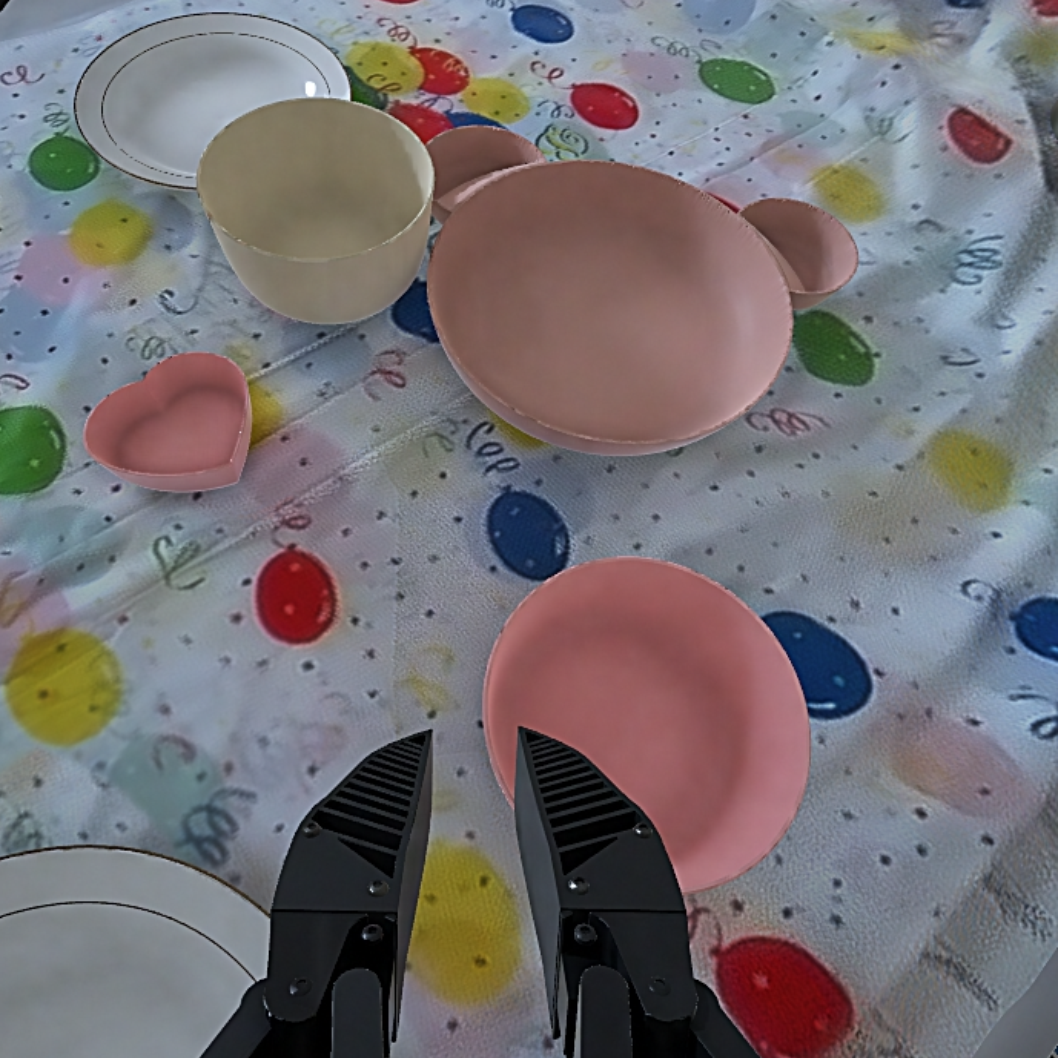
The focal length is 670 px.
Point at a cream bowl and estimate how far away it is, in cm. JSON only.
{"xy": [300, 215], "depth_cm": 36.3}
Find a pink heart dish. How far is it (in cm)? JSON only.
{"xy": [200, 392], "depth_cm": 31.9}
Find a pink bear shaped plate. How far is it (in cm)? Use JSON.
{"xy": [679, 332], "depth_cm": 35.0}
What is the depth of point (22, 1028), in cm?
21.6
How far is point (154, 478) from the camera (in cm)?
27.9
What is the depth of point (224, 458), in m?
0.31
